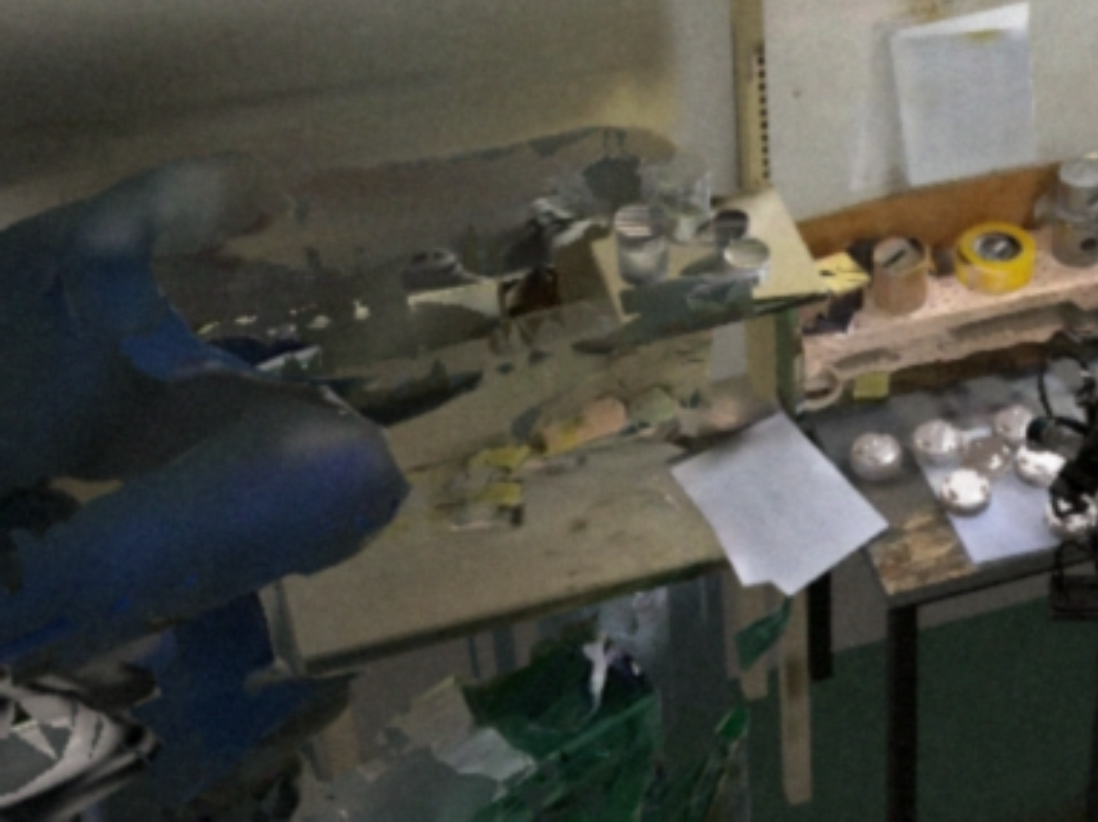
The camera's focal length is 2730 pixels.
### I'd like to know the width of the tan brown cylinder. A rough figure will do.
0.1 metres

